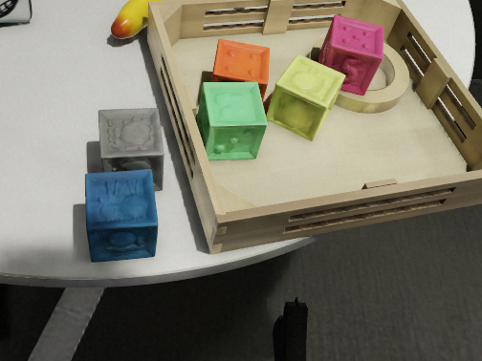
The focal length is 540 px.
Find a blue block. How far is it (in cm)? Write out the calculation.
Position in the image: (136, 230)
Edge pixels: (118, 171), (124, 259)
Size in pixels = √((124 − 118)² + (259 − 171)²) = 88 px
Real size ≈ 7.4 cm
Depth = focal length × real size ÷ size in pixels = 540 × 7.4 ÷ 88 = 45.4 cm
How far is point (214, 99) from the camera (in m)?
0.495
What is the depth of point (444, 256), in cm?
136.0
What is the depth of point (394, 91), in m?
0.581
